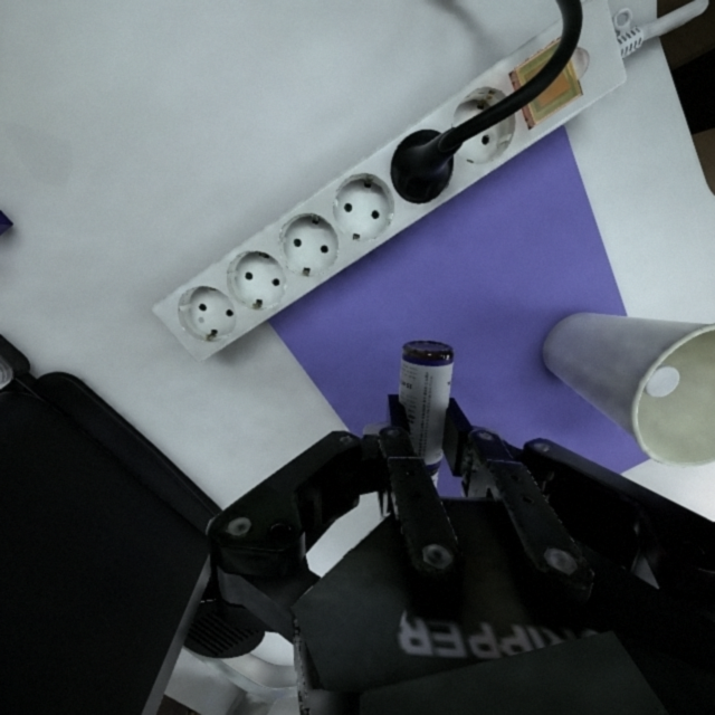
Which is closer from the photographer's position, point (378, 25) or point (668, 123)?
point (378, 25)

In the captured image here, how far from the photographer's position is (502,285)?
0.858 ft

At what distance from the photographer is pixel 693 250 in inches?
10.32

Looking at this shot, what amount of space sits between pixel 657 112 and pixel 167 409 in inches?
17.44

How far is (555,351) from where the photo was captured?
0.26m

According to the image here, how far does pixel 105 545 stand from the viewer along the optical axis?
0.772 ft

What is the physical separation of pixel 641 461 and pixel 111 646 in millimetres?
471

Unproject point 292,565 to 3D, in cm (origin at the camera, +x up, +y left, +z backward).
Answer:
(-4.9, 1.5, -7.5)

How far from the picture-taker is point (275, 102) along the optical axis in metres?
0.21

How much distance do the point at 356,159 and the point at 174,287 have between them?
16.7 centimetres

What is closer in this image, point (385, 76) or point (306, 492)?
point (306, 492)

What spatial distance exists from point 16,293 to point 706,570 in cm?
39.0

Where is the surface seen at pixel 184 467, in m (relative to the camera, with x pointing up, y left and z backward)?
(-0.104, 0.163, -0.304)

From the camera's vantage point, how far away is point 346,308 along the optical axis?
261mm

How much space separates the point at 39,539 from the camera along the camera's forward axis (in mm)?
206

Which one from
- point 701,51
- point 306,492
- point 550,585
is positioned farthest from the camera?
point 701,51

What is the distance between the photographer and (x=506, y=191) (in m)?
0.24
